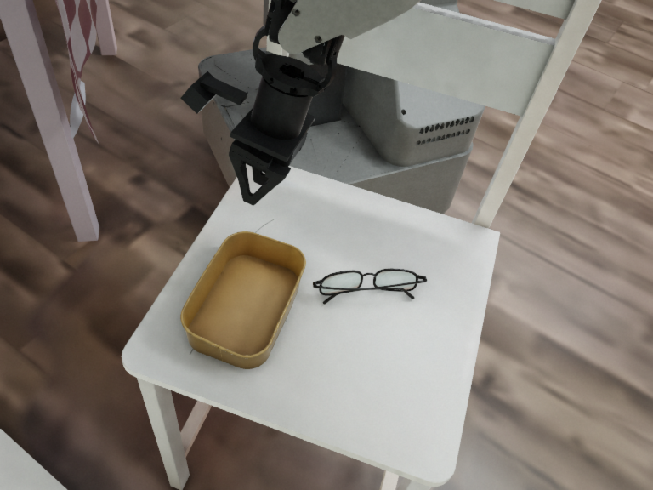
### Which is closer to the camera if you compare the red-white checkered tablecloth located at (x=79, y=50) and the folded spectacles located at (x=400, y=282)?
the folded spectacles

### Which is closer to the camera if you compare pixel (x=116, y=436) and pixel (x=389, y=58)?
pixel (x=389, y=58)

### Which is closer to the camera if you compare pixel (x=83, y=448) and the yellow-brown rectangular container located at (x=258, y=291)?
the yellow-brown rectangular container located at (x=258, y=291)

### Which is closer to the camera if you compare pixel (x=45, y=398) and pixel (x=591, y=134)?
pixel (x=45, y=398)

